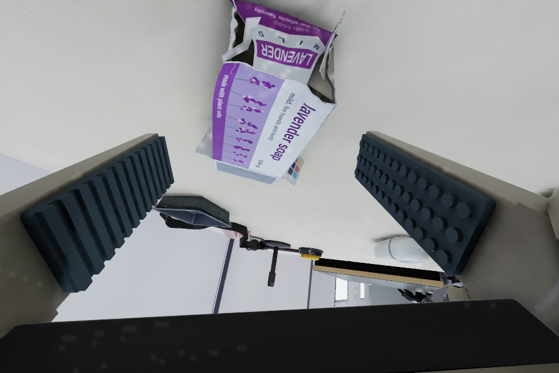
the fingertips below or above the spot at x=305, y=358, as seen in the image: Above
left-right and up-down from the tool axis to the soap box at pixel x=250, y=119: Left: 7 millimetres / up: 9 millimetres
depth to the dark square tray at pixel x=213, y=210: 414 millimetres
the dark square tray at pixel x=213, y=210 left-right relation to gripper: Left
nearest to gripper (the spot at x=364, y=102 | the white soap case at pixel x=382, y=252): The spot at x=364, y=102
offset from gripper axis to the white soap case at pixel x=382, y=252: Right: 242 millimetres / down: 293 millimetres
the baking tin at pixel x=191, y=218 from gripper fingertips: 443 millimetres
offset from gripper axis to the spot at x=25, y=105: Left: 222 millimetres / up: 5 millimetres
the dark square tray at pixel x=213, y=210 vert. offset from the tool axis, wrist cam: Down: 193 millimetres
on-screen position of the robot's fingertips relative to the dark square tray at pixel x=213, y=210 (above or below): Above
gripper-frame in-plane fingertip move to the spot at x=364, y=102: Right: 66 millimetres / up: 15 millimetres
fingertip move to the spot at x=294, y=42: Right: 13 millimetres / up: 42 millimetres / forward: 9 millimetres
